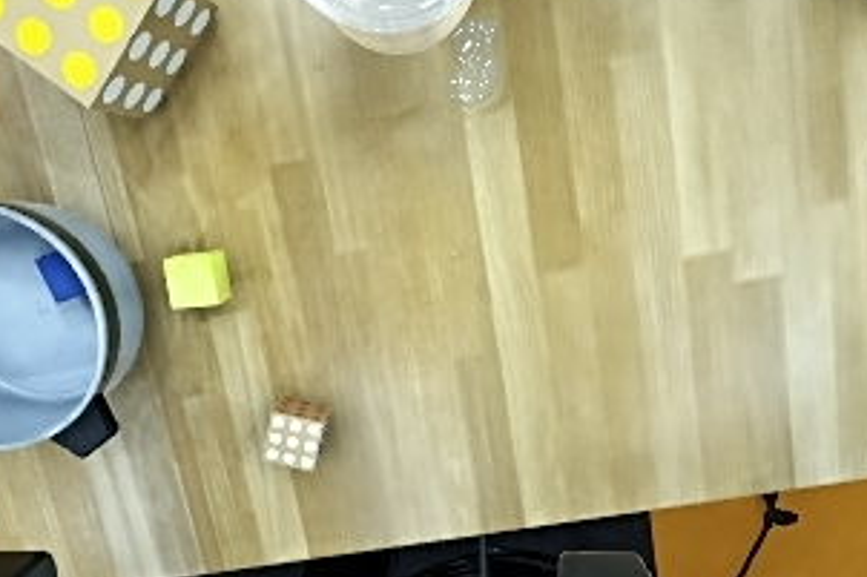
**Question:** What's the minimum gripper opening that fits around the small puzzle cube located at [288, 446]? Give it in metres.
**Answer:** Approximately 0.03 metres.

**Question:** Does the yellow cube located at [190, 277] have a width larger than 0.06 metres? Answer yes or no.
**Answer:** no

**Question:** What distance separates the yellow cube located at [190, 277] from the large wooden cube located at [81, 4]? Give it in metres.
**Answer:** Looks like 0.13 metres.

